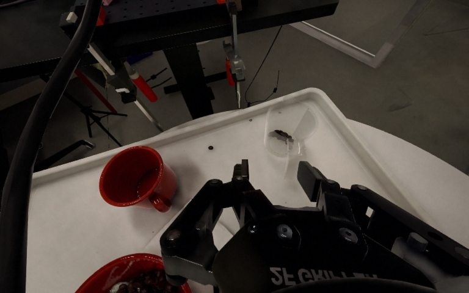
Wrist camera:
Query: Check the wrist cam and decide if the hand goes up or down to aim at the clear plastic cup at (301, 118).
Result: up
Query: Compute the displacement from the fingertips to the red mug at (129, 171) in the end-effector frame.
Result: 22.7 centimetres to the left, 5.7 centimetres down, 8.8 centimetres forward
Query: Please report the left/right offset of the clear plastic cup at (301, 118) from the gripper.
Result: 7.5 centimetres to the right
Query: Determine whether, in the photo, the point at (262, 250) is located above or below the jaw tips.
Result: below
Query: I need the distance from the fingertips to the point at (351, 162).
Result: 23.4 centimetres
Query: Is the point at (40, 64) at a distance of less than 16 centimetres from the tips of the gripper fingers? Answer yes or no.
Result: no
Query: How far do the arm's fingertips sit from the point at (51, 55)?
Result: 34.5 centimetres
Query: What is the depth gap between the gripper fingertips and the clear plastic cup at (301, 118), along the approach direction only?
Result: 14.8 centimetres
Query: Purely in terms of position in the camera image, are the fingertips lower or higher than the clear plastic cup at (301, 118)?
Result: lower
